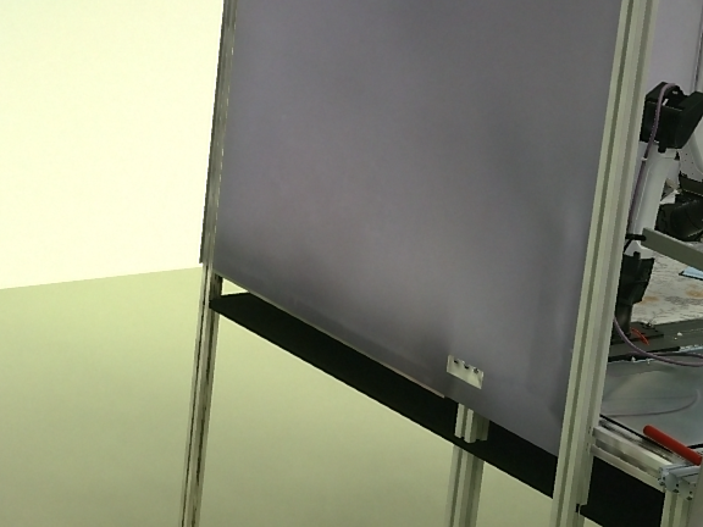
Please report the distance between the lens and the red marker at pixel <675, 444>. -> 4.04 metres
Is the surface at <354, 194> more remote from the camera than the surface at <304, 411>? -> No
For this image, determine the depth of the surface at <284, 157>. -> 4.73 metres
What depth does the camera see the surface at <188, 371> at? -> 6.44 metres
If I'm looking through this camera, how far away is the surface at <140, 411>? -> 6.14 metres
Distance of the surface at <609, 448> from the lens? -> 4.13 metres
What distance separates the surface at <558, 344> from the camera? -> 4.16 metres
